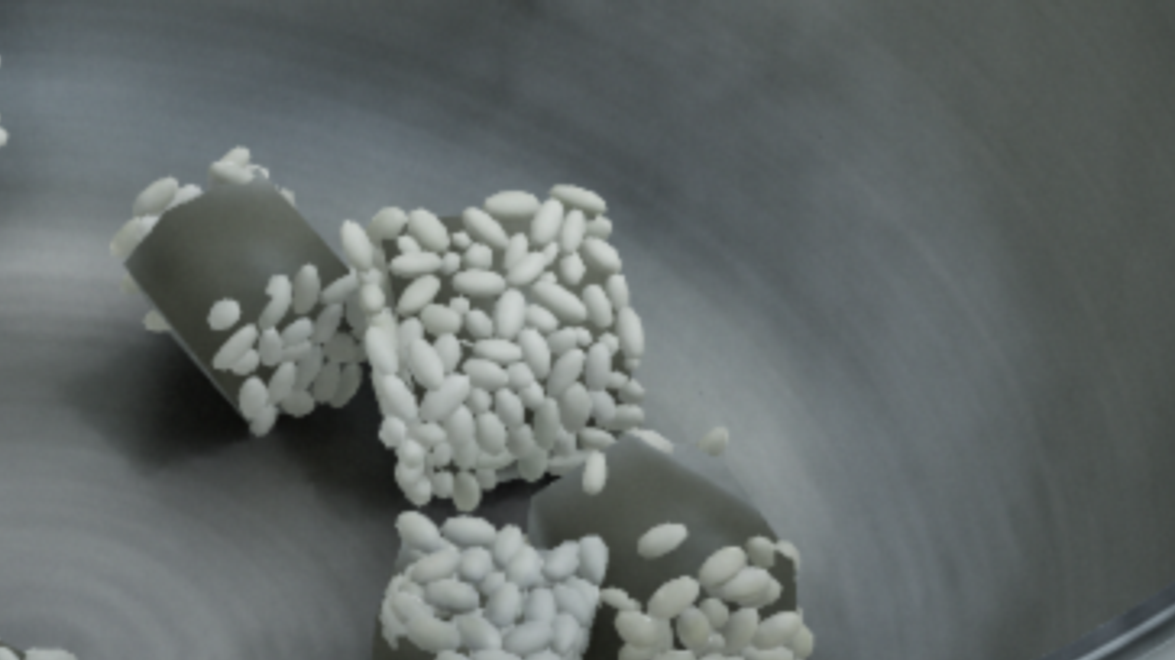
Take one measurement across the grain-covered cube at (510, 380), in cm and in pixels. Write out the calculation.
Physical size ≈ 2.3 cm
Endpoints: (475, 207), (531, 481)
Size in the image = √((531 − 475)² + (481 − 207)²) = 280 px
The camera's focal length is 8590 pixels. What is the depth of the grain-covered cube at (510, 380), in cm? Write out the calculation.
Distance = focal length × physical size ÷ size in the image = 8590 × 2.3 ÷ 280 = 70.6 cm
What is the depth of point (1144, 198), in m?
0.678
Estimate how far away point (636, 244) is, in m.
0.708
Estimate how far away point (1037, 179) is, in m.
0.689
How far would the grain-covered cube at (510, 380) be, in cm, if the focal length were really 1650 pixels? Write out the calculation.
Distance = focal length × physical size ÷ size in the image = 1650 × 2.3 ÷ 280 = 13.6 cm
